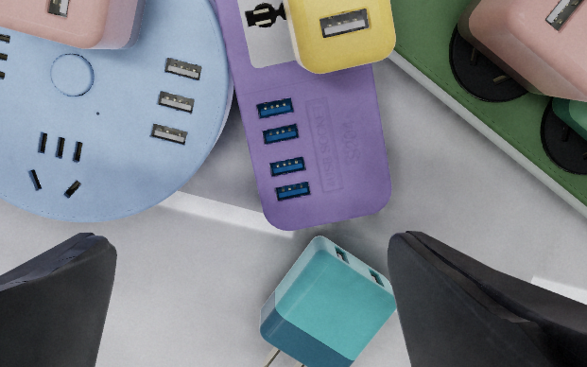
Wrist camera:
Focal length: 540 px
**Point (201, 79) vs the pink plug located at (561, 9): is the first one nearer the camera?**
No

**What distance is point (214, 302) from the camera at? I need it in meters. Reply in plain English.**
The z-distance from the camera to point (214, 302) is 0.245 m.

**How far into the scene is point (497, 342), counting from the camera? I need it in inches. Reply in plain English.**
Looking through the camera, point (497, 342) is about 3.6 in away.

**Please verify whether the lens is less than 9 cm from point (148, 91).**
No

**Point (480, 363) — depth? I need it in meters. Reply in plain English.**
Point (480, 363) sits 0.097 m from the camera.

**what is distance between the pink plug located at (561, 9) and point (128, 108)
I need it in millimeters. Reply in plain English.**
A straight line from the pink plug located at (561, 9) to point (128, 108) would be 140 mm long.

